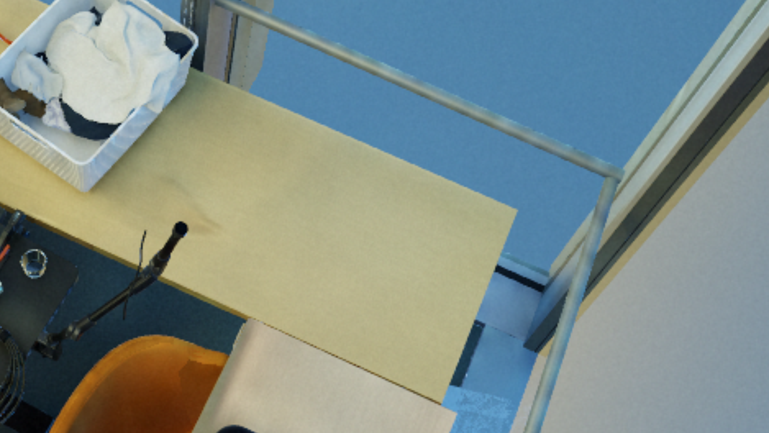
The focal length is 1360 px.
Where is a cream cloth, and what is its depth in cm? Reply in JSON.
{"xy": [92, 61], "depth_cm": 275.5}
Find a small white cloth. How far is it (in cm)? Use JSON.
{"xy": [30, 81], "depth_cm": 276.6}
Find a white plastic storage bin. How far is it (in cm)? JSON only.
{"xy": [87, 166], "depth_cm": 264.0}
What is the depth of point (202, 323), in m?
3.45
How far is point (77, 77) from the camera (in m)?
2.78
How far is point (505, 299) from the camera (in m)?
3.53
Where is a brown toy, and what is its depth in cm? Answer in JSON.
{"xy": [15, 104], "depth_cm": 271.7}
